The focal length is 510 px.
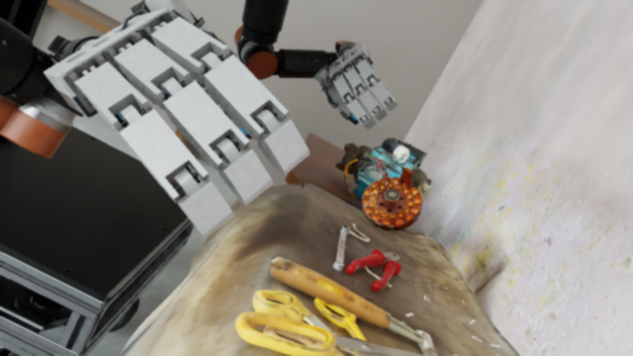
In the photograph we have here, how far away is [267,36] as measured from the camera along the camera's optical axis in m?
1.33

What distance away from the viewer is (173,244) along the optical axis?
107.5 centimetres

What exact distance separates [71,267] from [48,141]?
17.7cm

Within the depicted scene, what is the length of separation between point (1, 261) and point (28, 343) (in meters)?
0.11

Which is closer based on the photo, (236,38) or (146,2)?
(146,2)

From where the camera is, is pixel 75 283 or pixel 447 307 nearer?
pixel 75 283

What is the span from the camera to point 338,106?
1289mm

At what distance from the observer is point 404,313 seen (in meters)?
0.74

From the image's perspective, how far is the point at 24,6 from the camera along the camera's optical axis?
34.82 inches

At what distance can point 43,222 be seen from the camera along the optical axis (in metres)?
0.73

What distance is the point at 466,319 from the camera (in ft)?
2.72

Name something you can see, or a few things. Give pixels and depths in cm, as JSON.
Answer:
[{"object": "red handled pliers", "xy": [394, 268], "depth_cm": 83.7}, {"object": "silver wrench", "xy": [339, 265], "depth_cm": 76.0}, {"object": "copper wound motor stator", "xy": [375, 202], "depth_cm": 112.5}, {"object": "large yellow handled scissors", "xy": [296, 318], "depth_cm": 54.1}, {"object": "hammer", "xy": [285, 271], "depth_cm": 62.4}]

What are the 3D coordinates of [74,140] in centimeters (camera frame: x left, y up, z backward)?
(50.2, 7.7, -106.6)

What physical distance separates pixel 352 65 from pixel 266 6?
284 millimetres

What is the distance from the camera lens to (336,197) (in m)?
1.19

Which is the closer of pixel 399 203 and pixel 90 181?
pixel 90 181

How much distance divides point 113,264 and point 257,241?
0.21 m

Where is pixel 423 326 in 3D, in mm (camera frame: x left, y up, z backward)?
(-152, -211, -728)
